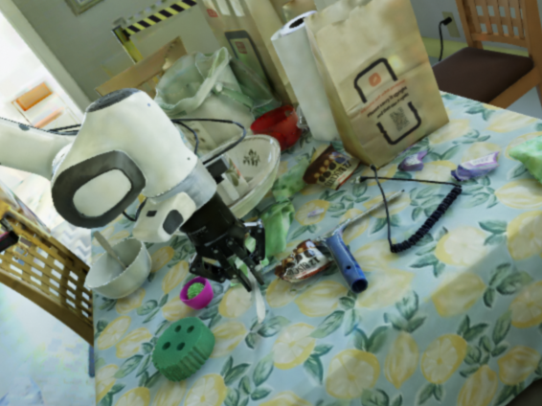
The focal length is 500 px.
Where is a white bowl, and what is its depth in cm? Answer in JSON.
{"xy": [105, 267], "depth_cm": 113.2}
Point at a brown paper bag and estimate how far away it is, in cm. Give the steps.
Pixel: (358, 84)
Edges: (324, 90), (427, 56)
Apparent span = √((427 - 324)² + (90 - 56)²) = 108 px
True span ≈ 19.4 cm
Depth = focal length · true span / apparent span = 500 · 19.4 / 108 = 89.8 cm
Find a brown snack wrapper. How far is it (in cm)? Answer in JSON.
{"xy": [307, 256], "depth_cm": 82.7}
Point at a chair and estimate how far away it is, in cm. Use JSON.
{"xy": [484, 85], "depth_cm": 153.8}
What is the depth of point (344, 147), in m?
1.057
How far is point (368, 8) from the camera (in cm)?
82.8
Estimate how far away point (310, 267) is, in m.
0.819
